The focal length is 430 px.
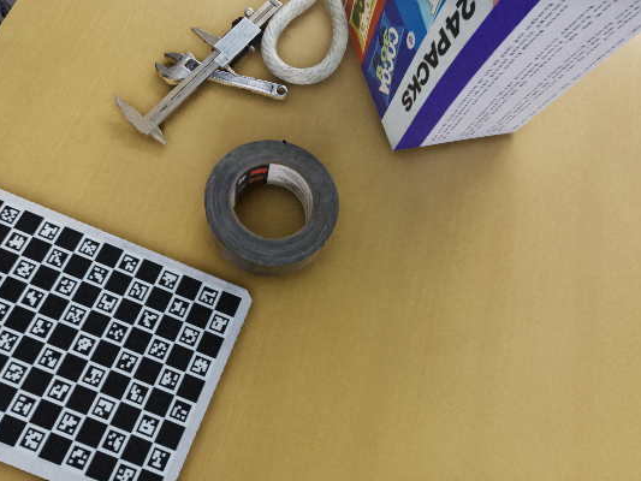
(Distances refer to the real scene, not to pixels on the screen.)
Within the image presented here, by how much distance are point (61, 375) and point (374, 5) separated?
469 mm

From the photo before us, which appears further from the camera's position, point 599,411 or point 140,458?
point 599,411

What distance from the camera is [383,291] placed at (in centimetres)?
44.2

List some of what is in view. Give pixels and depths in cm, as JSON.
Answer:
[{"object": "tape roll", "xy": [282, 164], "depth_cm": 41.4}, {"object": "silver calipers", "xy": [236, 42], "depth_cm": 48.5}, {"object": "adjustable spanner", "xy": [272, 88], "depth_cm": 48.6}]

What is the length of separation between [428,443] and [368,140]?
1.046ft

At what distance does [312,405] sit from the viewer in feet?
1.296

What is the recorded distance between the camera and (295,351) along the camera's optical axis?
407 millimetres

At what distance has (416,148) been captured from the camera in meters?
0.504

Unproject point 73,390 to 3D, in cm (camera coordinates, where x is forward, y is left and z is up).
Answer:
(35.6, 20.8, -12.6)

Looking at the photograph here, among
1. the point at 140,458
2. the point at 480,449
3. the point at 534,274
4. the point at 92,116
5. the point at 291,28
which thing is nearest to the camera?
the point at 140,458

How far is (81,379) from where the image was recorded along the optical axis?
1.180 ft

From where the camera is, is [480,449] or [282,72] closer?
[480,449]

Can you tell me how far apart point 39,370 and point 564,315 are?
20.19 inches

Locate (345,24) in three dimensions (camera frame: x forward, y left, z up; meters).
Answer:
(0.522, -0.030, 0.260)

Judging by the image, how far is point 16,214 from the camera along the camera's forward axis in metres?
0.391

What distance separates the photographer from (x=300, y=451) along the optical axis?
38.1 centimetres

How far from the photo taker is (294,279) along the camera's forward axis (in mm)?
428

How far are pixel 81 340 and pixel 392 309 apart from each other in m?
0.291
